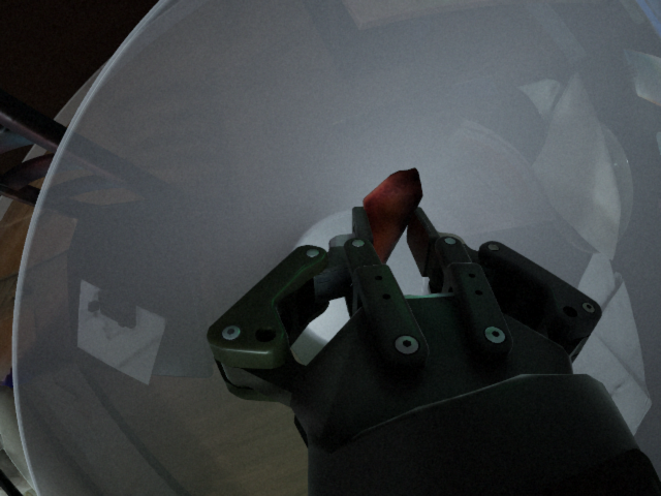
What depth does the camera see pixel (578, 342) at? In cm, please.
Approximately 8.2 cm.
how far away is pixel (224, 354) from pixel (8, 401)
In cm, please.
Approximately 139.6 cm.
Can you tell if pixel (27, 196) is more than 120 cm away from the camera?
Nope.
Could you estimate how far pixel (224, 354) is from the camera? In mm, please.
Approximately 80 mm.
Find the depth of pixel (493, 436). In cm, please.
Approximately 3.4 cm.
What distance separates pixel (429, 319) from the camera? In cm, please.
Approximately 9.0 cm.
